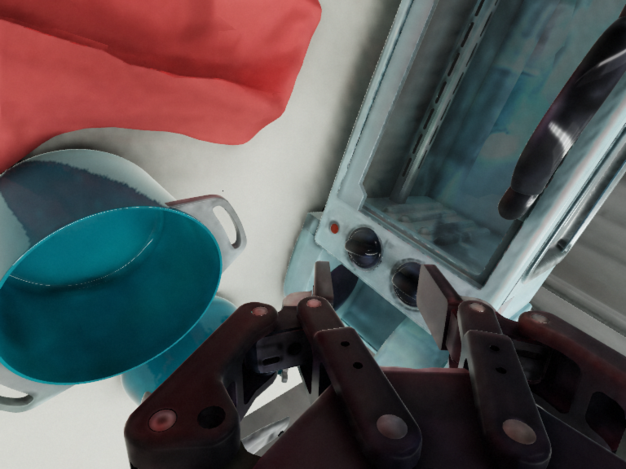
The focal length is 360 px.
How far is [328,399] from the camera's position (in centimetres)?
8.9

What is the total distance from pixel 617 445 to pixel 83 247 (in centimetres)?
28.4

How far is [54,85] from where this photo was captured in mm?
171

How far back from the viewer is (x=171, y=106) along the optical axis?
19.8cm

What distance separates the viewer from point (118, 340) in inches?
9.18

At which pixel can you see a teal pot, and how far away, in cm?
(101, 287), 26.5 cm

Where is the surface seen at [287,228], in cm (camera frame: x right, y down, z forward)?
(-2.7, -0.6, 38.6)

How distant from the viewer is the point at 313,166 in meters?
0.362

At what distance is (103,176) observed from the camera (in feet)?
0.612

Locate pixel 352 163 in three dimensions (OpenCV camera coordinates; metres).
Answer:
(0.035, -0.064, 0.326)

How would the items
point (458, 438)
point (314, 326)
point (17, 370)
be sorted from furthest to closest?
1. point (17, 370)
2. point (314, 326)
3. point (458, 438)

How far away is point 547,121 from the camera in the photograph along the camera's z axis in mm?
192

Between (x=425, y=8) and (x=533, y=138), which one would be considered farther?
(x=425, y=8)

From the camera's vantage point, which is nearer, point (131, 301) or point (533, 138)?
point (533, 138)

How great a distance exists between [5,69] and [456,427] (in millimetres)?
219

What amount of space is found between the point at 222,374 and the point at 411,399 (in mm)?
47

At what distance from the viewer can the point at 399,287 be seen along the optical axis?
28.6 cm

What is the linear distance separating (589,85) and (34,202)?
27.3 centimetres
